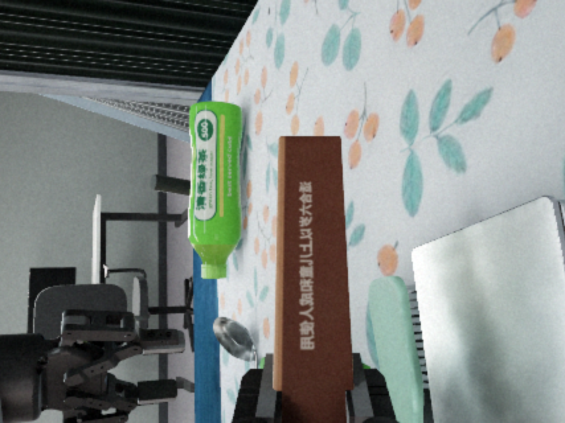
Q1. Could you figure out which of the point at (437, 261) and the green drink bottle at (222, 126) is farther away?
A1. the green drink bottle at (222, 126)

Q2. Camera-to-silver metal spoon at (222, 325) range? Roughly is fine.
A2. 63 cm

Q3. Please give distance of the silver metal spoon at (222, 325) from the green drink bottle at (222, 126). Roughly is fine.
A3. 23 cm

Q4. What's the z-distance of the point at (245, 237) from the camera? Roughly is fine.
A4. 66 cm

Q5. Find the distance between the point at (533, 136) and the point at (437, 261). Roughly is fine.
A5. 8 cm

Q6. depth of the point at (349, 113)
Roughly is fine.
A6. 42 cm

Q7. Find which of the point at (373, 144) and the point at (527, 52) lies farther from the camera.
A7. the point at (373, 144)

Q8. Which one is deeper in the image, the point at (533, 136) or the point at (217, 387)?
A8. the point at (217, 387)

